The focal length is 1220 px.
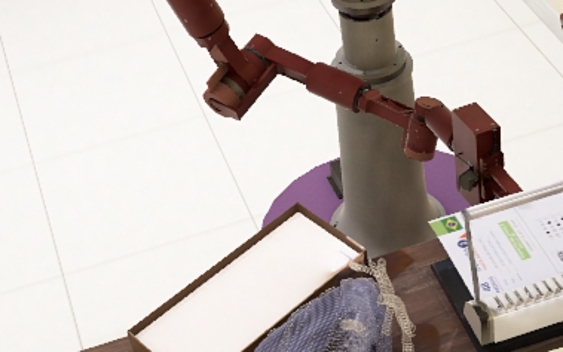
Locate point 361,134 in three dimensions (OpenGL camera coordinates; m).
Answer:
(0.155, 0.081, -2.375)

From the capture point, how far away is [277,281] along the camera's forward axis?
1.77 m

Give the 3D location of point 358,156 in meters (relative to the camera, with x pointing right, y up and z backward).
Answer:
(0.152, 0.038, -2.413)

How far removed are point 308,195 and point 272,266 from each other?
0.95 metres

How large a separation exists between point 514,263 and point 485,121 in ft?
0.85

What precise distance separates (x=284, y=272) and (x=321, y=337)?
0.22 meters

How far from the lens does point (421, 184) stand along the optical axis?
2.50 metres

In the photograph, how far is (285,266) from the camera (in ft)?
5.88

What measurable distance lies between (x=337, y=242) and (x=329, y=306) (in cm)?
21.3

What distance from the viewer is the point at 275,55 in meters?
2.25

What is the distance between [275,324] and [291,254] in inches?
6.04

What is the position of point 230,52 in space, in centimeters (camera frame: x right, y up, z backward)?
(-8.9, 21.8, -220.7)

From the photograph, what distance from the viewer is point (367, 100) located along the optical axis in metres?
2.15

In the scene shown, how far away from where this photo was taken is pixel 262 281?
5.819 feet

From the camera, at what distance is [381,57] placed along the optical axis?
229.5 cm

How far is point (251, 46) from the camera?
2.26 m

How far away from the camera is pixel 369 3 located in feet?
7.24
